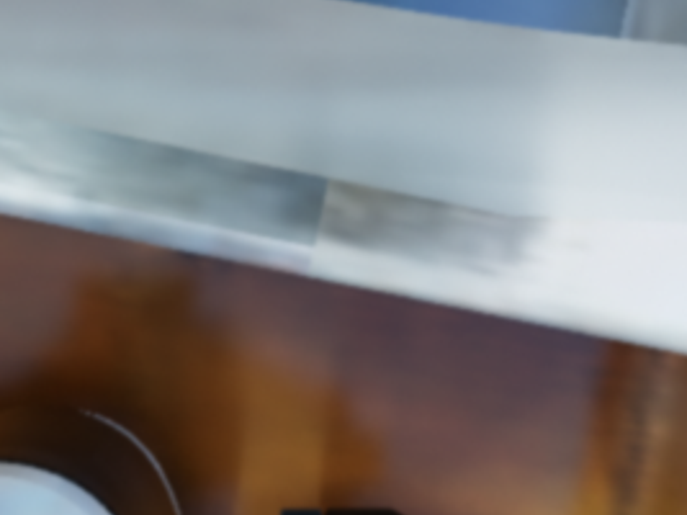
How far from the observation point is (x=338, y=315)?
11.9cm

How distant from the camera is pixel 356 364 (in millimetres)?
120

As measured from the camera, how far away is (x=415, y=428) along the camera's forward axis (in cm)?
12.2

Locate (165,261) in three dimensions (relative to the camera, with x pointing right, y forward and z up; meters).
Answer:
(-0.023, 0.115, -0.001)

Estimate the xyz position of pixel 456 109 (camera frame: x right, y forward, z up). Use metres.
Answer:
(0.003, 0.028, 0.004)

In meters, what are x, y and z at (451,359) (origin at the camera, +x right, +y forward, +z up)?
(0.013, 0.122, -0.013)

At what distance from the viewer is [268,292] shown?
118 mm

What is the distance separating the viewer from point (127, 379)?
0.379 ft

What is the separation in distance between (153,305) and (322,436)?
0.091 feet

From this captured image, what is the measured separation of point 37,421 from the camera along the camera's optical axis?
105mm

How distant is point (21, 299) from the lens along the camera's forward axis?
0.113 m

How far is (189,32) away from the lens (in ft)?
0.076

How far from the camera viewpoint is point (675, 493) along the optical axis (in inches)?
5.03
